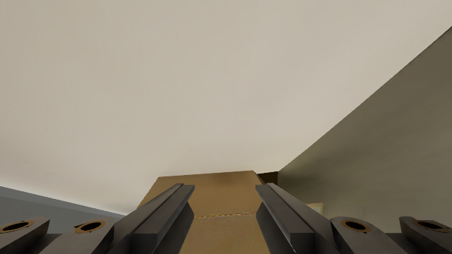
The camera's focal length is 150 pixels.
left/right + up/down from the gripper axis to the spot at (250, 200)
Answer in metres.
Right: 0.026 metres; down: 0.021 metres
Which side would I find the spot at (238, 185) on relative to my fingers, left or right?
Right
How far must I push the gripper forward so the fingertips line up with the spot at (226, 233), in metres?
Roughly 0.052 metres
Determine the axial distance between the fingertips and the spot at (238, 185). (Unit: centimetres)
Roughly 9.0 centimetres
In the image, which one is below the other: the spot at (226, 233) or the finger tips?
The spot at (226, 233)
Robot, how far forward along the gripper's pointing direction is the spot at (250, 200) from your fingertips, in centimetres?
Roughly 6.1 centimetres
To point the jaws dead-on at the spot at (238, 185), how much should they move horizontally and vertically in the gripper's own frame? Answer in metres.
Right: 0.016 metres; down: 0.014 metres
